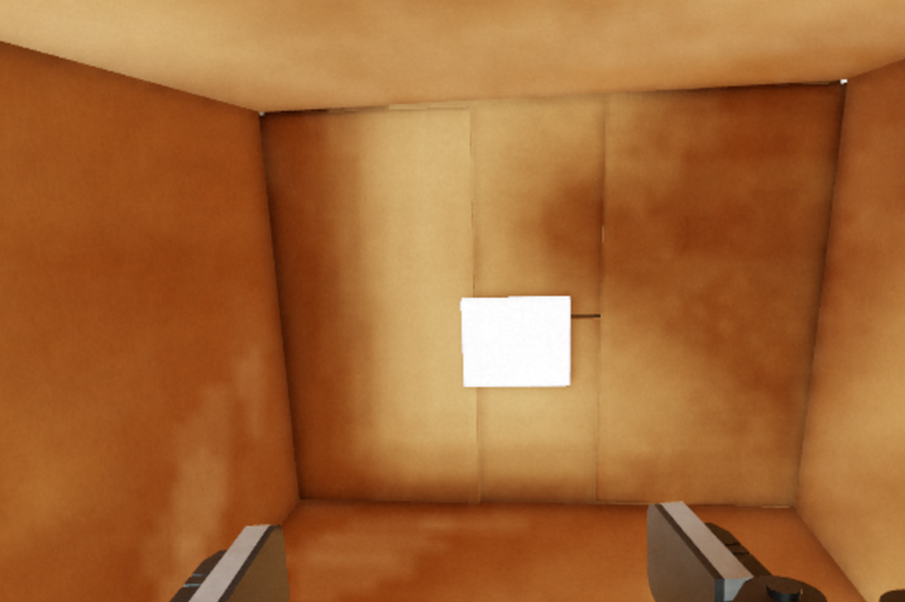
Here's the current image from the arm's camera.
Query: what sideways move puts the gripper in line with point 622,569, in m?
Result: right by 0.092
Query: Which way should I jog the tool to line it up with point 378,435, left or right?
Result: left
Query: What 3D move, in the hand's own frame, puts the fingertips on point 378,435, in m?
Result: left by 0.054; down by 0.056; forward by 0.288
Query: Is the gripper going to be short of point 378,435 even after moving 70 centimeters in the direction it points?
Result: Nope
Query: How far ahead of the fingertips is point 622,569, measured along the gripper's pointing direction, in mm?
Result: 196
